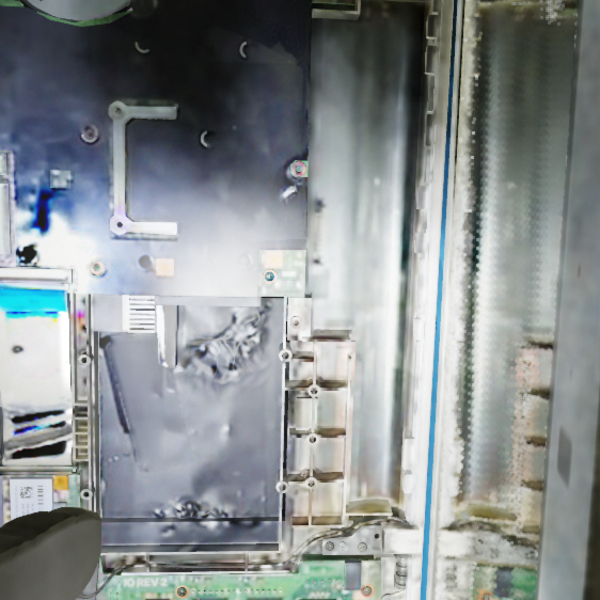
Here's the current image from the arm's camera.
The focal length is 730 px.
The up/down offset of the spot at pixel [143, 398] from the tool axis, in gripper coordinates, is 2.8 cm down.
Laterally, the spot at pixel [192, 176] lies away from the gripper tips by 5.5 cm to the left.
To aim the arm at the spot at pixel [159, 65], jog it 6.5 cm to the left and 9.9 cm up.
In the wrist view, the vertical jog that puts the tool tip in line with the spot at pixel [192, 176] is 5.9 cm up.
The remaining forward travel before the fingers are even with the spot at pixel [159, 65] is 16.5 cm.
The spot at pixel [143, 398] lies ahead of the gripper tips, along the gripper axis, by 17.4 cm.
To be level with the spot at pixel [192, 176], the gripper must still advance 16.5 cm.
